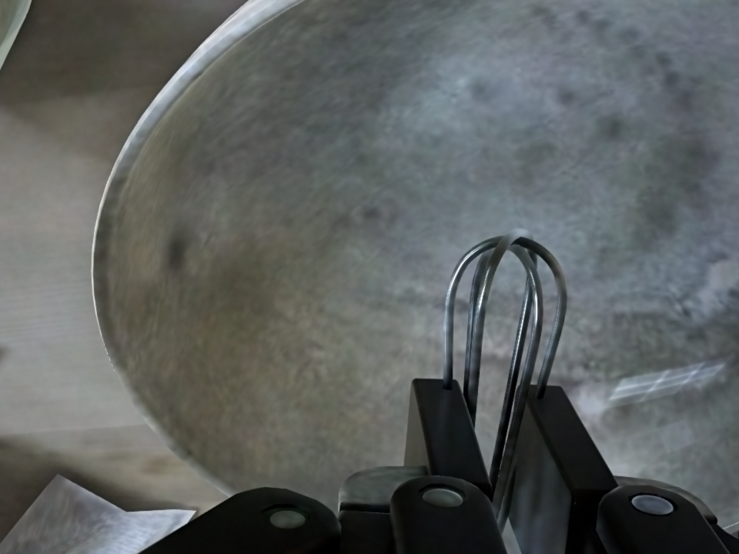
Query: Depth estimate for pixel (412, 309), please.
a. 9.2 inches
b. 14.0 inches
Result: a
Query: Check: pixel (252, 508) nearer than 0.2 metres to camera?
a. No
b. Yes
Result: b
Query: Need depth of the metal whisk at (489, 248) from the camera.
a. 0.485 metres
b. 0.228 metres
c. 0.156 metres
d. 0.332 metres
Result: c
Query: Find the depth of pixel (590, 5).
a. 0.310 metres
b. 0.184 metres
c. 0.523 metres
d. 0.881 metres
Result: b
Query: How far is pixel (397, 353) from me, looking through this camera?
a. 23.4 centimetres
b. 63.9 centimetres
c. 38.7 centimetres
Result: a
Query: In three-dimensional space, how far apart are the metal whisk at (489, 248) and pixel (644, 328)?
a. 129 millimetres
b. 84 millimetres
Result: b
